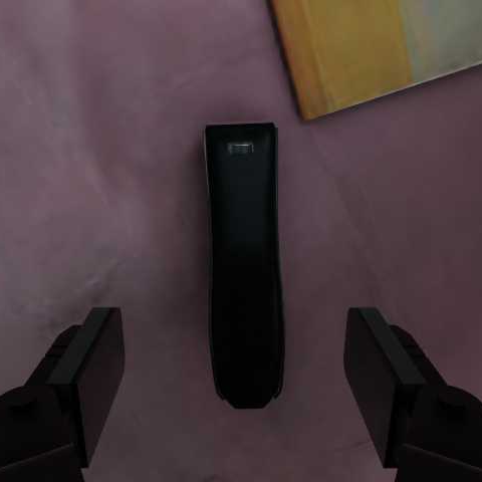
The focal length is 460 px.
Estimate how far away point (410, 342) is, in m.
0.116
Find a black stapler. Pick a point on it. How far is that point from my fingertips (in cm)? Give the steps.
Where the fingertips would meet: pixel (234, 337), depth ≈ 13.1 cm
Black stapler: pixel (241, 260), depth ≈ 18.1 cm
Ahead = object depth - fingertip depth = 18.1 - 13.1 = 5.0 cm
Right of the fingertips ≈ 0.3 cm
Down from the fingertips ≈ -2.0 cm
Straight-line distance = sqrt(ahead^2 + right^2 + down^2) = sqrt(5.0^2 + 0.3^2 + (-2.0)^2) = 5.4 cm
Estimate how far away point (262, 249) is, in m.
0.181
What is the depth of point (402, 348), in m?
0.106
